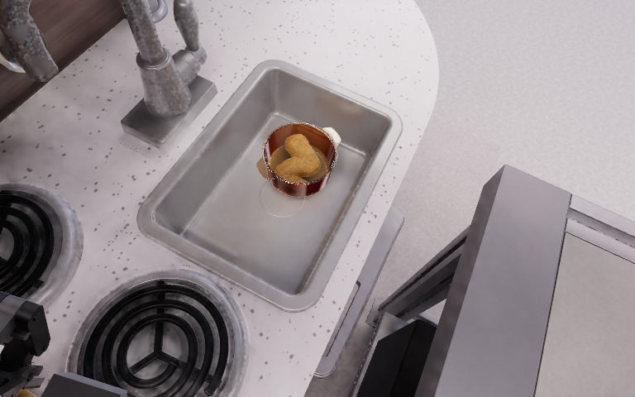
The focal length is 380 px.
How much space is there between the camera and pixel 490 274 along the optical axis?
284mm

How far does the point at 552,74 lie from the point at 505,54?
16.7 cm

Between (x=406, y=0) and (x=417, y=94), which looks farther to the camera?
(x=406, y=0)

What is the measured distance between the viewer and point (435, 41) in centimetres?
131.2

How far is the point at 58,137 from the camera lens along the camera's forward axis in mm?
382

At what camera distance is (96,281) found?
1.059 feet

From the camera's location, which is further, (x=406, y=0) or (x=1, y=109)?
(x=406, y=0)

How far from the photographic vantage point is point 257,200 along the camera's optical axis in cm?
44.8

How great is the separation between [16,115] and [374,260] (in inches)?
16.73

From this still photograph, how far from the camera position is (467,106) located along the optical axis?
1189mm

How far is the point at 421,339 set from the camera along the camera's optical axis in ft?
1.519

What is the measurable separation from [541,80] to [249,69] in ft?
3.908

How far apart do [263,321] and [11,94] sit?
336 mm

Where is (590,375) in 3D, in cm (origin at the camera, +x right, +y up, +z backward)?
(18.4, -11.9, -25.8)

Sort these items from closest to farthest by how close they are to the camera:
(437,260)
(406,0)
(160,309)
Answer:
(160,309) < (437,260) < (406,0)

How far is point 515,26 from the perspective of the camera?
4.565 feet

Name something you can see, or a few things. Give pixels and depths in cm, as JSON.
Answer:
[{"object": "tap lever", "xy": [188, 31], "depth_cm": 36.4}, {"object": "tap spout", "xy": [26, 30], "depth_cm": 24.1}, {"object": "brown chicken drumstick", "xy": [302, 165], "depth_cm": 44.7}]

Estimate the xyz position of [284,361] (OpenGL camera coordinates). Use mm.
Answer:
(-26, -131, -309)
